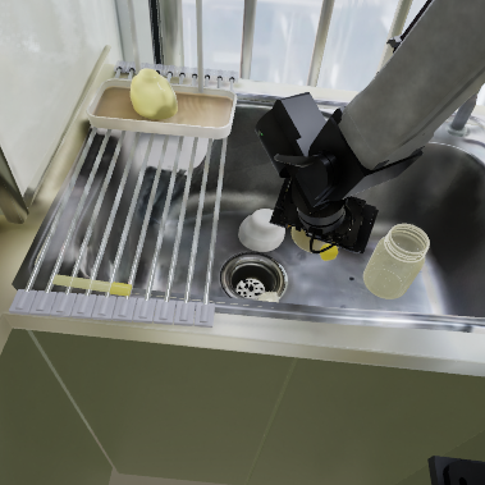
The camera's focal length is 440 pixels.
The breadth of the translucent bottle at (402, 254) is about 0.07 m.
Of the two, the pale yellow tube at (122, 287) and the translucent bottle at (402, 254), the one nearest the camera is the pale yellow tube.
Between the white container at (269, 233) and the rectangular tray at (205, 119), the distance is 0.22 m.
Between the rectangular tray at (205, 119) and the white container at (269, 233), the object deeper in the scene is the white container.
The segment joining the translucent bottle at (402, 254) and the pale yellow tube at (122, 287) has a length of 0.41 m.
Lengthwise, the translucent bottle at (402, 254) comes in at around 0.12 m.
